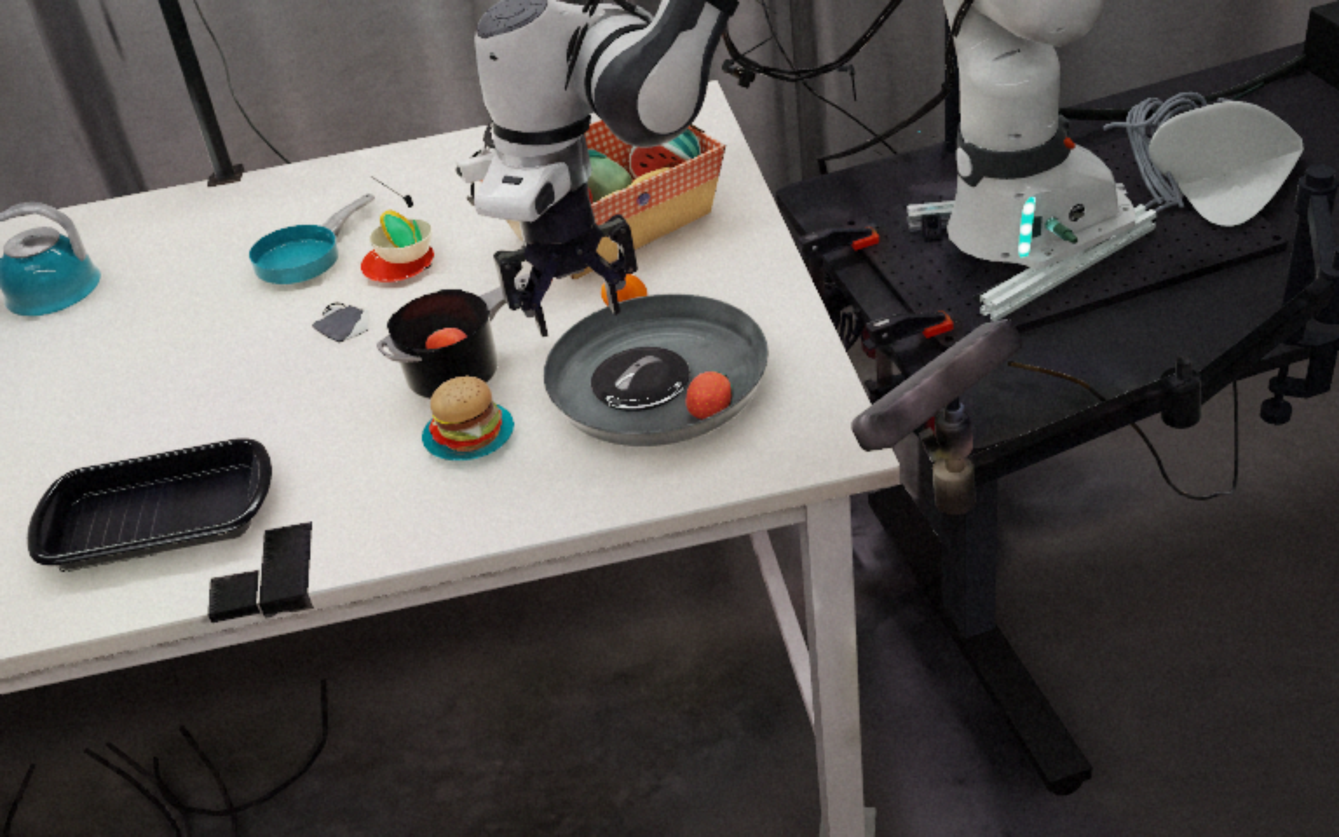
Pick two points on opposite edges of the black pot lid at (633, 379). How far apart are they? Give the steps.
Actual span: about 11.0 cm
Edges: (591, 379), (688, 379)
Apparent span = 688 - 591 = 97 px
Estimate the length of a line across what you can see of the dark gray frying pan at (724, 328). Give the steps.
Actual span: about 24.6 cm
Edges: (543, 369), (765, 369)
Apparent span = 765 - 543 = 222 px
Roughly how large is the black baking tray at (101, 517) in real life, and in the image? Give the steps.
Actual span: about 25.5 cm
Edges: (28, 528), (270, 482)
Apparent span = sqrt((270 - 28)^2 + (528 - 482)^2) = 246 px
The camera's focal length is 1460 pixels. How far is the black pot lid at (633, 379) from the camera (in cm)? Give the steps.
Depth = focal length * actual span / apparent span = 1460 * 11.0 / 97 = 165.6 cm
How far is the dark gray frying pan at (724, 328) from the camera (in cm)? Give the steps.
Depth = focal length * actual span / apparent span = 1460 * 24.6 / 222 = 161.8 cm
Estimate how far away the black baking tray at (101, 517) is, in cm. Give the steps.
Depth = focal length * actual span / apparent span = 1460 * 25.5 / 246 = 151.3 cm
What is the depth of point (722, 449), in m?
1.53
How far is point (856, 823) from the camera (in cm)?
187.4
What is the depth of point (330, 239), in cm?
194.0
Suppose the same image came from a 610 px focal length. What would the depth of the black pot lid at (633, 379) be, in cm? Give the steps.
Depth = focal length * actual span / apparent span = 610 * 11.0 / 97 = 69.2 cm
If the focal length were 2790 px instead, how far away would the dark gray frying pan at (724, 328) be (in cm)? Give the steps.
Depth = focal length * actual span / apparent span = 2790 * 24.6 / 222 = 309.2 cm
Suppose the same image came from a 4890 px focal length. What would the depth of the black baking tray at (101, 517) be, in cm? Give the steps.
Depth = focal length * actual span / apparent span = 4890 * 25.5 / 246 = 506.9 cm
